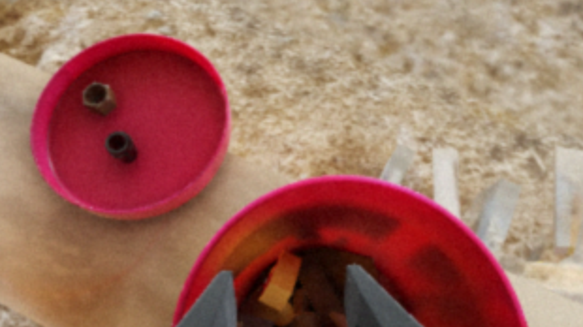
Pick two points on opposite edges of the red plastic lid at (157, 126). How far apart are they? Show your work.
True size ≈ 12.2 cm
Edge pixels: (30, 126), (231, 126)
Apparent size = 231 - 30 = 201 px
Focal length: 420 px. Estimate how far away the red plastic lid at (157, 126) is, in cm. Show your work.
Distance from the camera = focal length · true size / apparent size = 420 · 12.2 / 201 = 25.5 cm
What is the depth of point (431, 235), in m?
0.162
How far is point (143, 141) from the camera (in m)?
0.262
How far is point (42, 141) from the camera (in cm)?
25.9
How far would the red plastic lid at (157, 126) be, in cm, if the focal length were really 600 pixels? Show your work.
Distance from the camera = focal length · true size / apparent size = 600 · 12.2 / 201 = 36.4 cm
